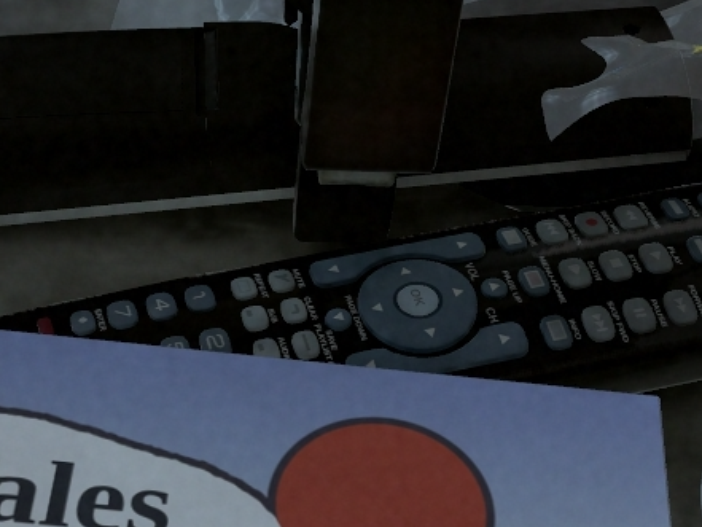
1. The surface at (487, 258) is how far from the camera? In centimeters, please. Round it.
About 41 cm
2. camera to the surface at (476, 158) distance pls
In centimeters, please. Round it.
About 44 cm
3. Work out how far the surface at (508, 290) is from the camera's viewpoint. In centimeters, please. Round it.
About 40 cm
